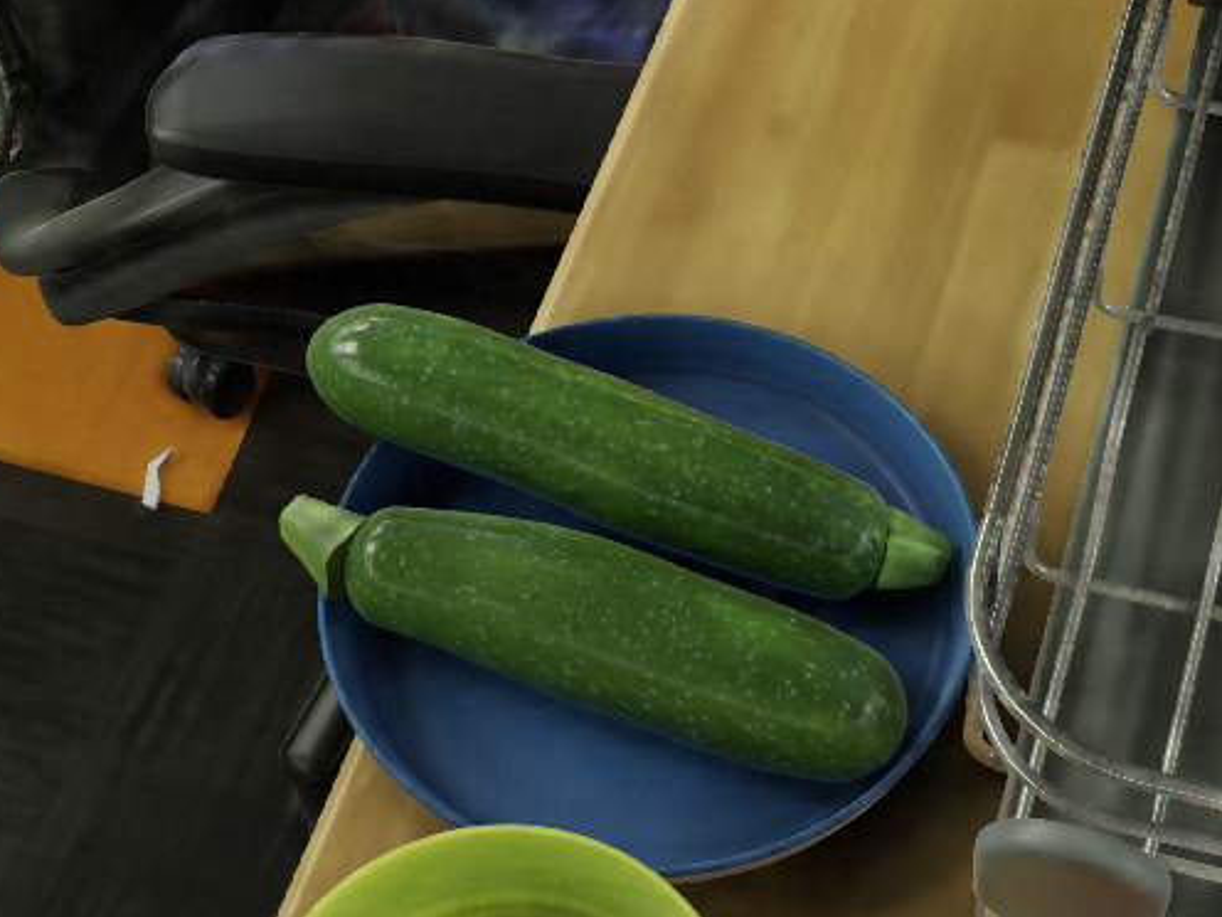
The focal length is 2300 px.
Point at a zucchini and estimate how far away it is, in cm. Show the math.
Pixel: (631, 629)
Endpoints: (284, 510), (904, 735)
Size in pixels = sqrt((904 - 284)**2 + (735 - 510)**2) = 660 px
Actual size ~ 18.5 cm
Depth = focal length * actual size / size in pixels = 2300 * 18.5 / 660 = 64.5 cm
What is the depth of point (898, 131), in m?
0.760
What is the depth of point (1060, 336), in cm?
60.5
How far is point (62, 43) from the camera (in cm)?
112.4
